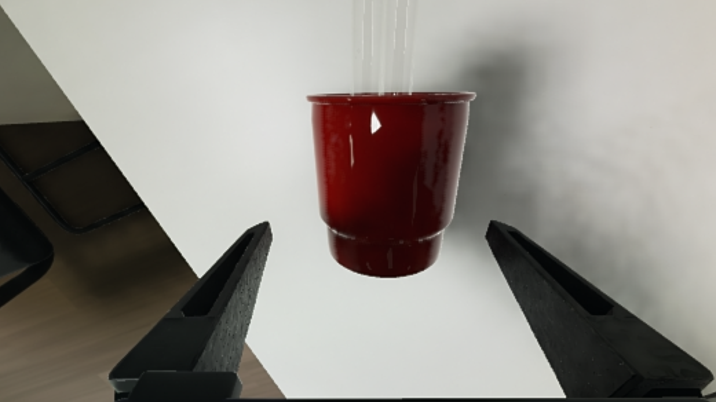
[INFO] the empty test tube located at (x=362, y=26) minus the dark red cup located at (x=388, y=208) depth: 0.026 metres
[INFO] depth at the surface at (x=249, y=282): 0.094 metres
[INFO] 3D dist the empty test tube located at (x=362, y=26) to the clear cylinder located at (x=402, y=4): 0.022 metres
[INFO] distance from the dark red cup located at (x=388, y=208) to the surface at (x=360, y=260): 0.035 metres
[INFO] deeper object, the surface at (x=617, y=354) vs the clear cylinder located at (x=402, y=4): the clear cylinder located at (x=402, y=4)
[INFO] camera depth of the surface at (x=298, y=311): 0.239 metres
